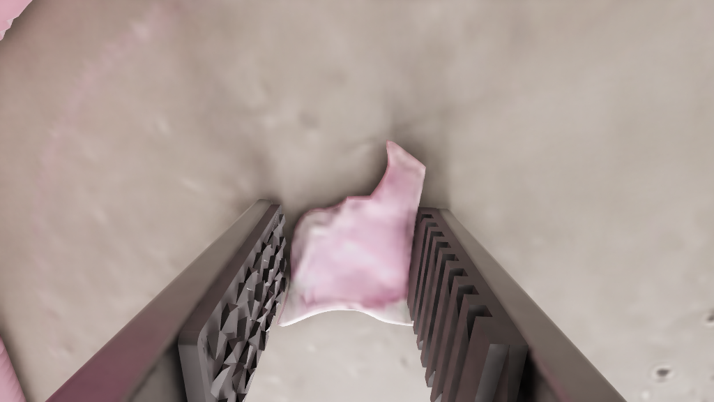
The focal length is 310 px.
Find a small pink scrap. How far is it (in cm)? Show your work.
Pixel: (344, 259)
Edge pixels: (293, 229), (413, 239)
Size in the image = √((413 − 293)² + (239 − 229)²) = 120 px
Physical size ≈ 2.6 cm
Distance = focal length × physical size ÷ size in the image = 310 × 2.6 ÷ 120 = 6.7 cm
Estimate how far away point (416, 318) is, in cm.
6.3
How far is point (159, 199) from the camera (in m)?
0.066
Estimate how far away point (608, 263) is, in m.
0.073
